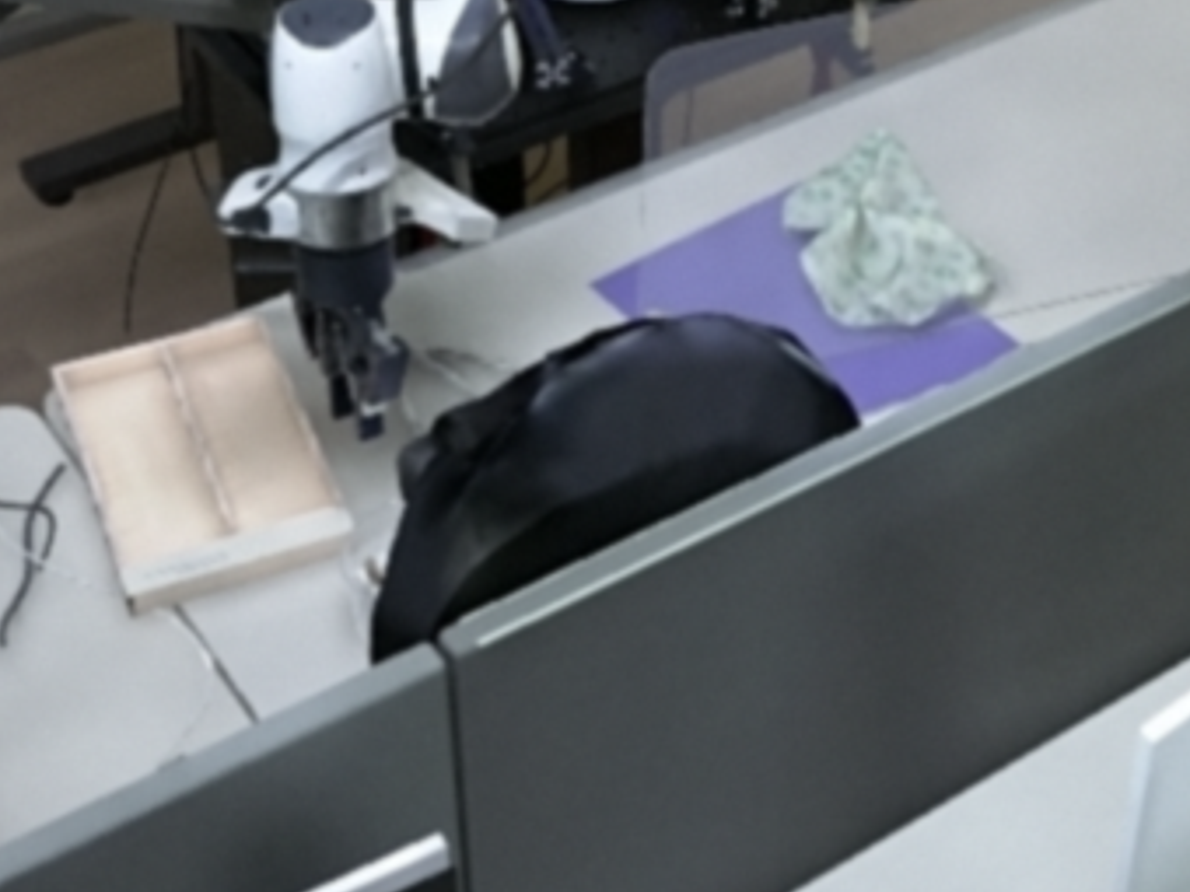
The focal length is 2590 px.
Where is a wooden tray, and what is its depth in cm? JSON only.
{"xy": [187, 456], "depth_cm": 217.3}
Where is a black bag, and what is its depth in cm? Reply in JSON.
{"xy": [544, 456], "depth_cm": 158.9}
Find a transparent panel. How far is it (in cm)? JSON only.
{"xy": [904, 103], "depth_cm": 217.4}
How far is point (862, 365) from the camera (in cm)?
233.2
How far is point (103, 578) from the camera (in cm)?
206.5
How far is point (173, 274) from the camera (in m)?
3.450
